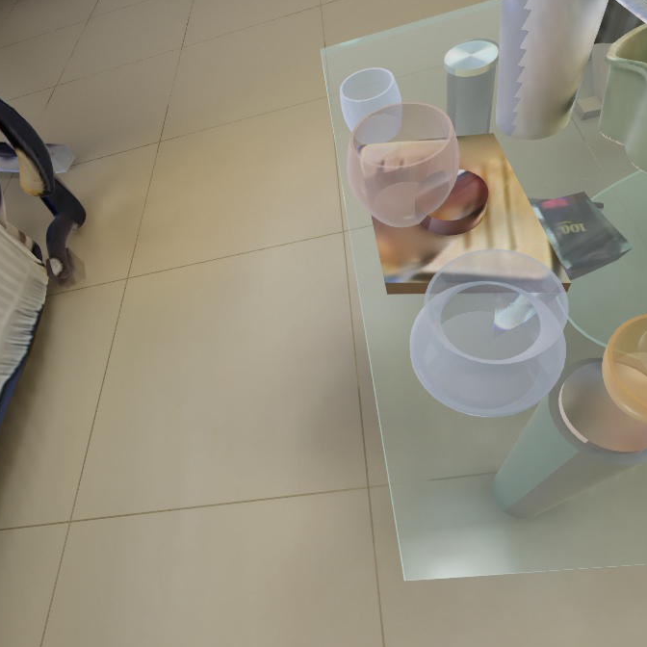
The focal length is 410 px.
- closer to camera (the translucent pink container seen at (398, 174) vs the surface at (279, 503)): The translucent pink container seen at (398, 174).
- more distant: the clear glass container seen at (488, 349) or the surface at (419, 0): The surface at (419, 0).
- range delta the surface at (306, 263) minus the surface at (461, 204): 0.624 m.
